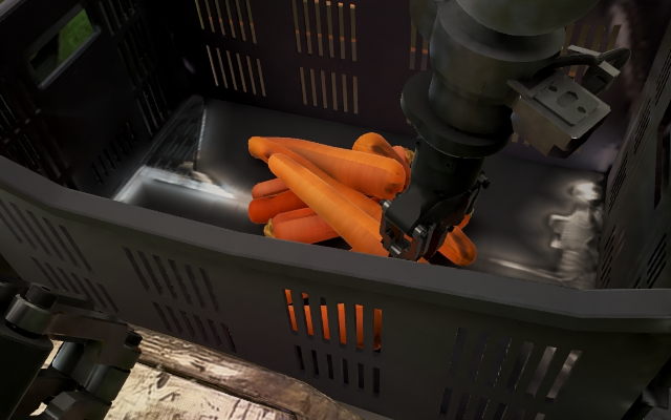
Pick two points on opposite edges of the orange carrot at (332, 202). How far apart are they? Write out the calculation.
True size ≈ 2.9 cm
Endpoints: (320, 216), (340, 194)
Apparent size = √((340 - 320)² + (216 - 194)²) = 30 px
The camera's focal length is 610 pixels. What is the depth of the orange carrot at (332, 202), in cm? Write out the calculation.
Distance from the camera = focal length · true size / apparent size = 610 · 2.9 / 30 = 59.0 cm
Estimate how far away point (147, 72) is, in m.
0.724
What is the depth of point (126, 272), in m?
0.504
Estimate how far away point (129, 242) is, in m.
0.458
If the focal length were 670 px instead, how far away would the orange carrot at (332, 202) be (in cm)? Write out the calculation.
Distance from the camera = focal length · true size / apparent size = 670 · 2.9 / 30 = 64.8 cm
